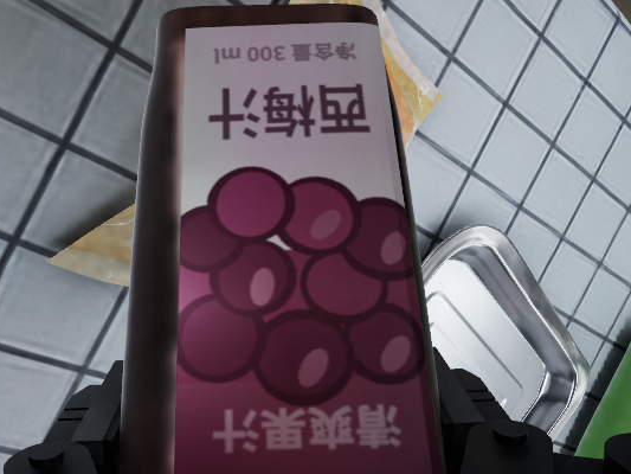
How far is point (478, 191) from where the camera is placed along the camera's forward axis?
0.385m

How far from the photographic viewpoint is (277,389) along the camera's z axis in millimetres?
117

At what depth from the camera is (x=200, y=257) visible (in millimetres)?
127

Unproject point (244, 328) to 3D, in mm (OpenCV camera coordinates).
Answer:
(-12, 15, 122)

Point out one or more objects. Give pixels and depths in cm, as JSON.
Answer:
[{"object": "dark purple juice bottle", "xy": [232, 204], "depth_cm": 13.2}]

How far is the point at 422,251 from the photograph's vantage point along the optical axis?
375 mm

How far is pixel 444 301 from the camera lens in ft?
1.273

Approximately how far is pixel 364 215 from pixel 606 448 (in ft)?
0.176

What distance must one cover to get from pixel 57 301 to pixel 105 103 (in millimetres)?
75

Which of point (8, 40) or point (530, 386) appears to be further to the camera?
point (530, 386)

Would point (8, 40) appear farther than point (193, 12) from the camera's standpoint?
Yes

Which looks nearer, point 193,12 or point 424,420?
point 424,420

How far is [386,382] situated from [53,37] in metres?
0.183

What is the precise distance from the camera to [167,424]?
0.114 m

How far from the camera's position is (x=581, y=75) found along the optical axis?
40.4 cm

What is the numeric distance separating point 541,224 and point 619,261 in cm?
9.0

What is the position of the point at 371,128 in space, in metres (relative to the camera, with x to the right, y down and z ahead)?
(0.011, -0.021, 0.142)

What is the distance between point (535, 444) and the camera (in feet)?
0.358
